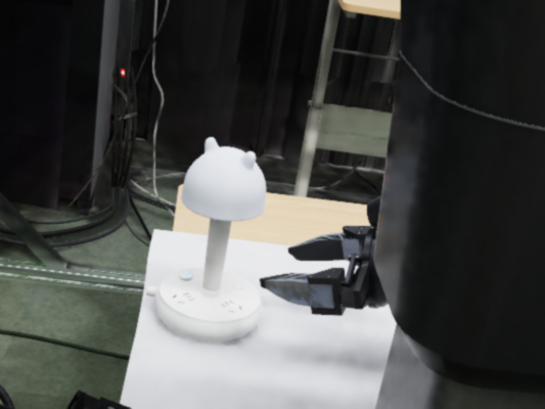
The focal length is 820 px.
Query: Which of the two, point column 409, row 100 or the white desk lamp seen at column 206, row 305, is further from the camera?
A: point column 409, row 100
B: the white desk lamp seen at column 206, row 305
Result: B
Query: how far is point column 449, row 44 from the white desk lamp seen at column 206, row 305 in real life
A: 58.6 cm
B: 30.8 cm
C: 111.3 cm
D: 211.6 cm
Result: A
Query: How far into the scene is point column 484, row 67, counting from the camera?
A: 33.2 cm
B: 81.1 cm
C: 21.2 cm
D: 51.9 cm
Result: A
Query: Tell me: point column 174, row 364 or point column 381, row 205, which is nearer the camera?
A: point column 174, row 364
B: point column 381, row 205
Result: B
